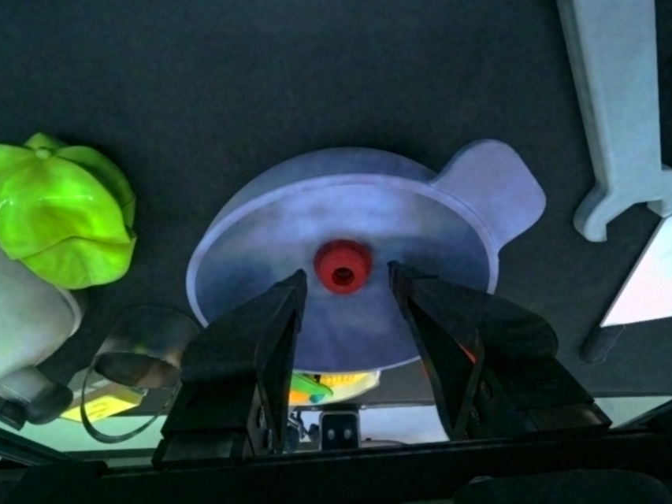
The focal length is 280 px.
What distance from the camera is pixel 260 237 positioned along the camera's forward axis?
14.4cm

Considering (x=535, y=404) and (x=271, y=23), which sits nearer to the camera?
(x=535, y=404)

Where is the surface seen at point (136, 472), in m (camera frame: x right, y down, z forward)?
(-0.043, 0.047, 0.060)

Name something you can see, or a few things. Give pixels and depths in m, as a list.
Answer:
- grey wrench [605, 64]: 0.097 m
- red toy nut [358, 273]: 0.152 m
- dark metallic round container [148, 343]: 0.176 m
- green toy [64, 193]: 0.097 m

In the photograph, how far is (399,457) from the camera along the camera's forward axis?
5.8 centimetres

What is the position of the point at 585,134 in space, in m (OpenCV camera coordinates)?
(0.108, -0.051, 0.123)

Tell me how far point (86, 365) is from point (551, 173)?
1.218 feet

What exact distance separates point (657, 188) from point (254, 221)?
19.0cm

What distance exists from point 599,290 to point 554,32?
182mm

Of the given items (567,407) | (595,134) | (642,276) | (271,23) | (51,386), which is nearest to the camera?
(567,407)

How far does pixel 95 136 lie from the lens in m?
0.119

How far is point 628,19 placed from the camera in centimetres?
8.9

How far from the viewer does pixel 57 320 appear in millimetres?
159

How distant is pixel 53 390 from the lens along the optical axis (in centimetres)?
15.8

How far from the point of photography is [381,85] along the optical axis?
0.109 meters

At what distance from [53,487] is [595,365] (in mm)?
392

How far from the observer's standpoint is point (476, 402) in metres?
0.081

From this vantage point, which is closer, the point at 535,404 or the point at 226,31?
the point at 535,404
